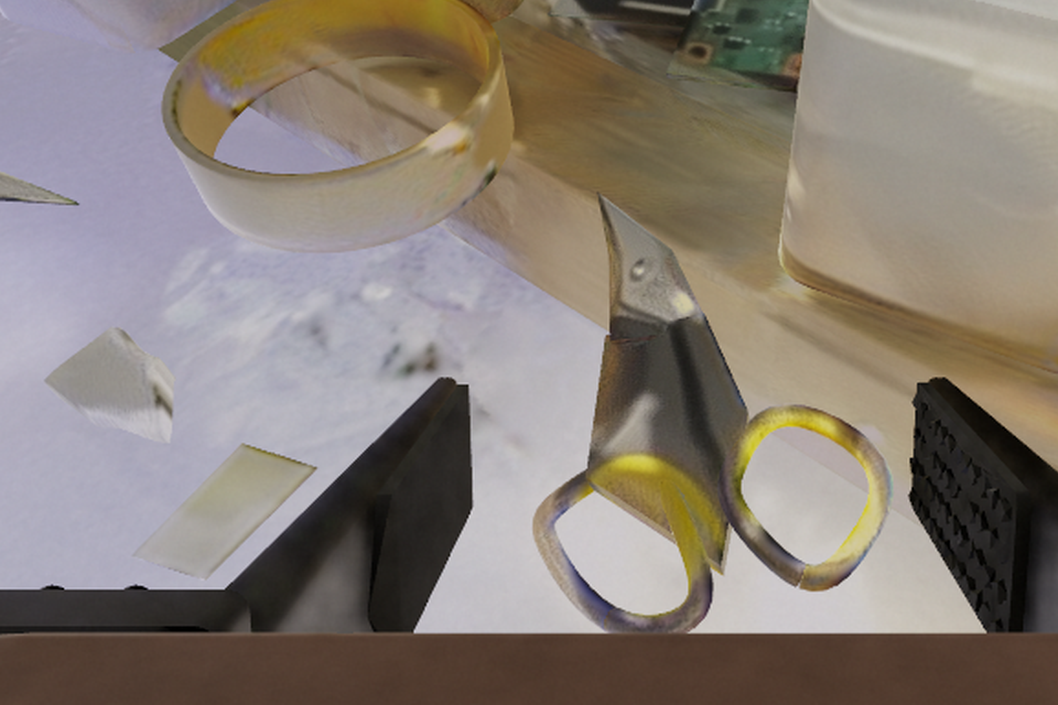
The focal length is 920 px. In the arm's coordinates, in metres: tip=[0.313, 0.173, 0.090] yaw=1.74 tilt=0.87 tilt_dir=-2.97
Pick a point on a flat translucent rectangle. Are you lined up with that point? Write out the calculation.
Flat translucent rectangle: at (231, 502)
Going straight down, the gripper lands at: (691, 455)
Offset right in the picture: about -0.091 m
Offset up in the picture: about -0.004 m
Picture right, in the arm's axes = (cos(yaw), sin(yaw)) = (cos(1.74), sin(1.74)) = (-0.168, 0.986)
Picture up, in the arm's axes = (-sin(yaw), cos(yaw)) = (-0.986, -0.168)
Move = offset right * picture right + offset up * picture up = -0.091 * (-0.168, 0.986) + (-0.004) * (-0.986, -0.168) = (0.019, -0.089) m
Target = tip + move = (0.313, 0.173) + (0.019, -0.089) = (0.332, 0.084) m
Distance to move = sqrt(0.019^2 + (-0.089)^2) = 0.091 m
Lined up (within 0.02 m)? 0.091 >= 0.02, so no
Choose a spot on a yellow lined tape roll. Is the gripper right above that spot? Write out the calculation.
Yellow lined tape roll: at (383, 200)
Going straight down, the gripper lands at: (691, 455)
Offset right in the picture: about -0.072 m
Offset up in the picture: about 0.066 m
Picture right, in the arm's axes = (cos(yaw), sin(yaw)) = (cos(1.74), sin(1.74)) = (-0.168, 0.986)
Picture up, in the arm's axes = (-sin(yaw), cos(yaw)) = (-0.986, -0.168)
Move = offset right * picture right + offset up * picture up = -0.072 * (-0.168, 0.986) + 0.066 * (-0.986, -0.168) = (-0.053, -0.082) m
Target = tip + move = (0.313, 0.173) + (-0.053, -0.082) = (0.260, 0.091) m
Distance to move = sqrt((-0.053)^2 + (-0.082)^2) = 0.098 m
Lined up (within 0.02 m)? 0.098 >= 0.02, so no
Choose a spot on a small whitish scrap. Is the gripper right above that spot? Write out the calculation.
Small whitish scrap: at (114, 383)
Going straight down, the gripper lands at: (691, 455)
Offset right in the picture: about -0.120 m
Offset up in the picture: about 0.020 m
Picture right, in the arm's axes = (cos(yaw), sin(yaw)) = (cos(1.74), sin(1.74)) = (-0.168, 0.986)
Picture up, in the arm's axes = (-sin(yaw), cos(yaw)) = (-0.986, -0.168)
Move = offset right * picture right + offset up * picture up = -0.120 * (-0.168, 0.986) + 0.020 * (-0.986, -0.168) = (0.000, -0.122) m
Target = tip + move = (0.313, 0.173) + (0.000, -0.122) = (0.313, 0.051) m
Distance to move = sqrt(0.000^2 + (-0.122)^2) = 0.122 m
Lined up (within 0.02 m)? 0.122 >= 0.02, so no
